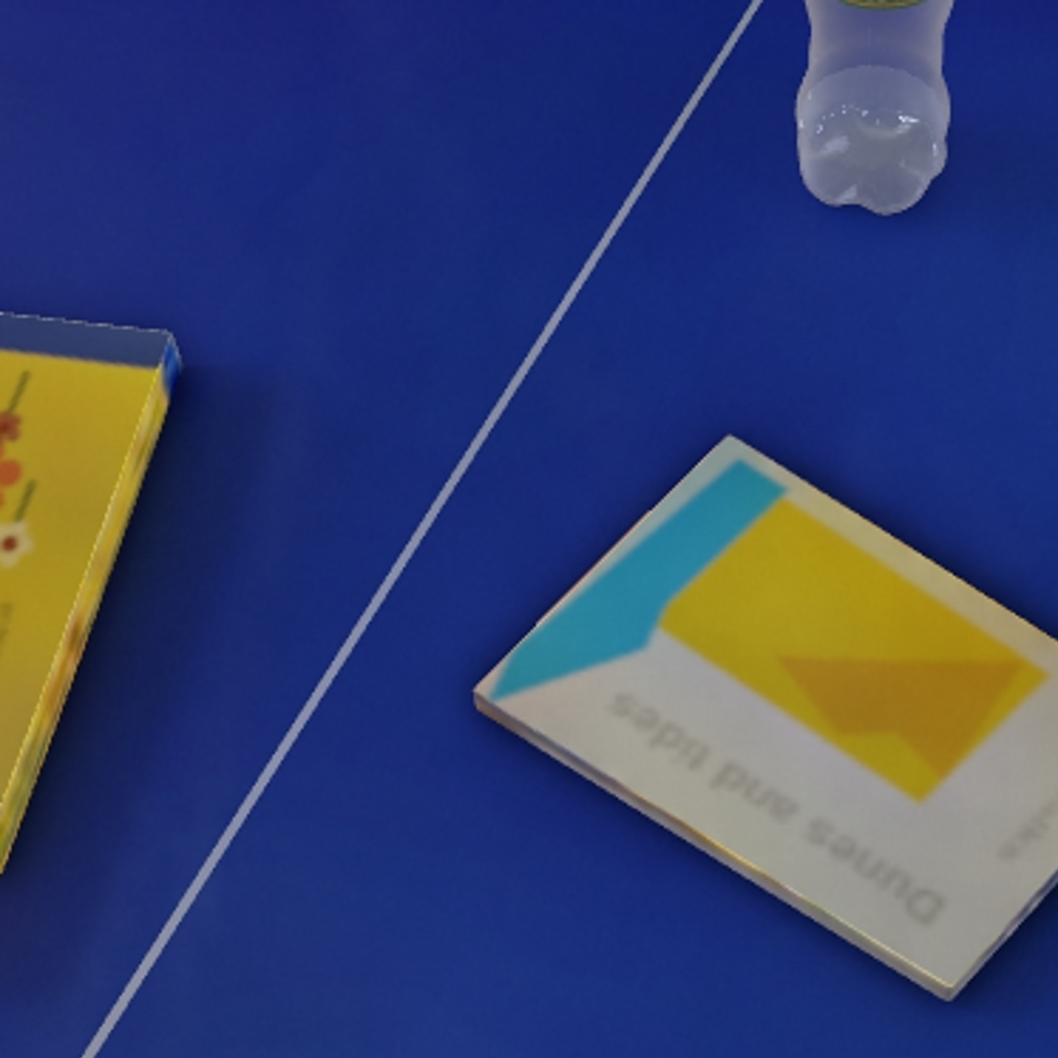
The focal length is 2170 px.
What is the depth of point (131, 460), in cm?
81.1
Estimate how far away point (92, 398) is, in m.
0.823
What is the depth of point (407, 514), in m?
0.816
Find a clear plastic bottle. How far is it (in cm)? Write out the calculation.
Position in the image: (843, 131)
Endpoints: (797, 104), (949, 108)
Size in the image = √((949 - 797)² + (108 - 104)²) = 152 px
True size ≈ 6.1 cm
Depth = focal length × true size / size in the image = 2170 × 6.1 / 152 = 87.1 cm
